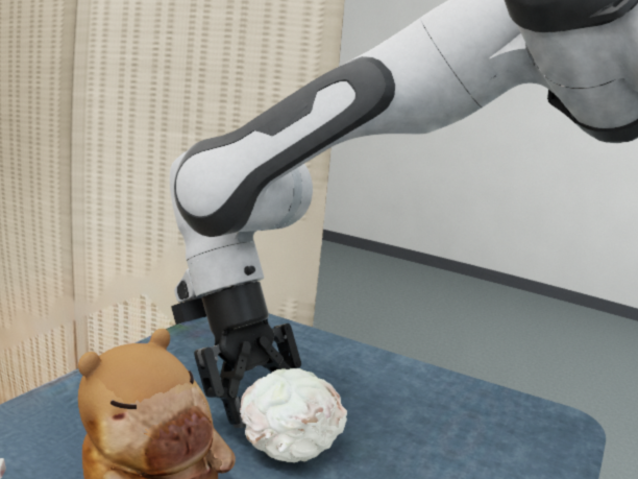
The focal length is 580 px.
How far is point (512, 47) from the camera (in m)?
0.458
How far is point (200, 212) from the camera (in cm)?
56.4
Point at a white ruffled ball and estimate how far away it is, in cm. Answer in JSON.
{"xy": [309, 410], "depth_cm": 62.1}
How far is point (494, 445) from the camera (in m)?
0.709
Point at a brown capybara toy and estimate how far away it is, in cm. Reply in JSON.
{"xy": [150, 475], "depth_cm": 48.2}
